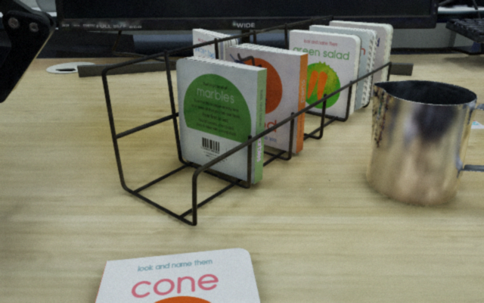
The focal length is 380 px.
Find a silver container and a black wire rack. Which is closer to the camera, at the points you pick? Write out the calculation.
Silver container: at (417, 115), depth ≈ 28.2 cm
Black wire rack: at (325, 96), depth ≈ 39.6 cm
Comparison: 28.2 < 39.6
Answer: silver container
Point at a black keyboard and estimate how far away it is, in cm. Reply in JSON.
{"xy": [477, 25], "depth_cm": 70.5}
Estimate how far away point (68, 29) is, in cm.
73.9
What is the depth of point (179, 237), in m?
0.276
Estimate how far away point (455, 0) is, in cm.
92.9
